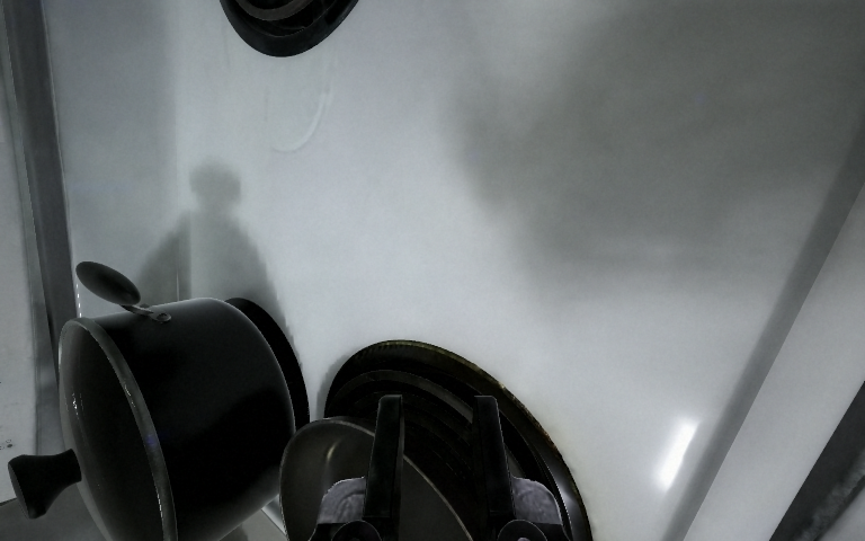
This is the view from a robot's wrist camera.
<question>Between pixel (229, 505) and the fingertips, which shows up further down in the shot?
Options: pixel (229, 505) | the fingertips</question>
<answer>pixel (229, 505)</answer>
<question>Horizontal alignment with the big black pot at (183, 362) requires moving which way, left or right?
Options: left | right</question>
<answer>left</answer>
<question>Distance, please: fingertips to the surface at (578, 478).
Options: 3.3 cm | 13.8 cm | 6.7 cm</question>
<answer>13.8 cm</answer>
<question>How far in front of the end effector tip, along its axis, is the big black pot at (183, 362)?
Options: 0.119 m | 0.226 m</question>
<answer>0.119 m</answer>
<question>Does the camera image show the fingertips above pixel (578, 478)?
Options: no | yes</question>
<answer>yes</answer>
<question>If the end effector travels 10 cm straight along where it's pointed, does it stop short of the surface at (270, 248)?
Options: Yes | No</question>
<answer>Yes</answer>
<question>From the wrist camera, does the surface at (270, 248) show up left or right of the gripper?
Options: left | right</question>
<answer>left</answer>
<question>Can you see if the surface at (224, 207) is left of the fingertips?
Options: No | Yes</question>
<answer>Yes</answer>
